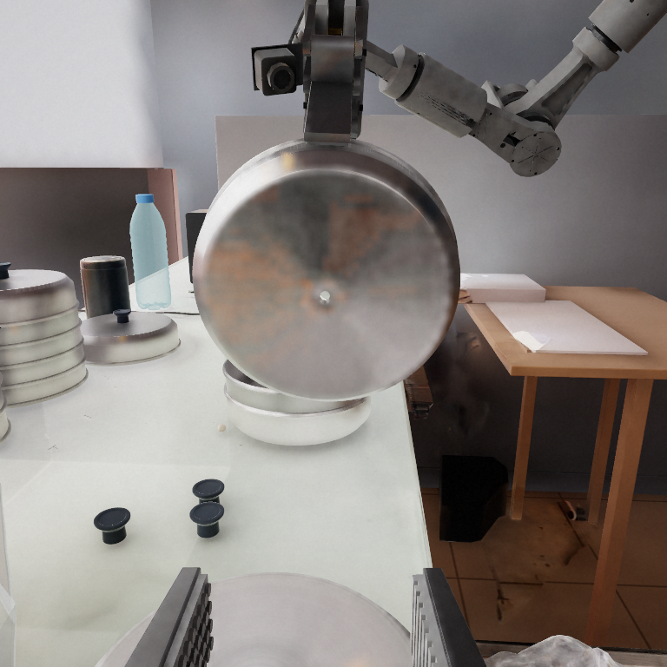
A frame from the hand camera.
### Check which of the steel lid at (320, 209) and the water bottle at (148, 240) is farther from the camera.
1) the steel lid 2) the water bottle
2)

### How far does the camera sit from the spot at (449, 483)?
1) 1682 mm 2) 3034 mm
1)

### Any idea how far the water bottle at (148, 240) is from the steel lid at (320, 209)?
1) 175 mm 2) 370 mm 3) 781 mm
3)

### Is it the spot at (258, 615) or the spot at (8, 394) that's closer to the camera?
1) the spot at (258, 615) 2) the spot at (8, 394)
1)

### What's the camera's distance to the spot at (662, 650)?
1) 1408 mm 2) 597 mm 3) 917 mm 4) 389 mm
4)

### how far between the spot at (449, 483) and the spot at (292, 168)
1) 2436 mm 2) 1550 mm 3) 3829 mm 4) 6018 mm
2)

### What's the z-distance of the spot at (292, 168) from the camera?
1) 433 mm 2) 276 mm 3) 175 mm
2)

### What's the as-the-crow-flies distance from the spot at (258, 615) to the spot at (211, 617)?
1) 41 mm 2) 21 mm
2)

